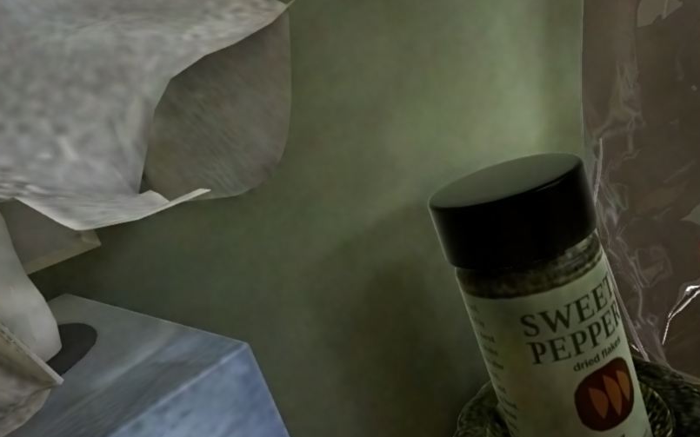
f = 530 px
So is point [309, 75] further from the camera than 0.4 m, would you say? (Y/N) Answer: N
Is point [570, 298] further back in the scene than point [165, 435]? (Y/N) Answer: Y
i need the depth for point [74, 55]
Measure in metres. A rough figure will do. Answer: 0.06 m
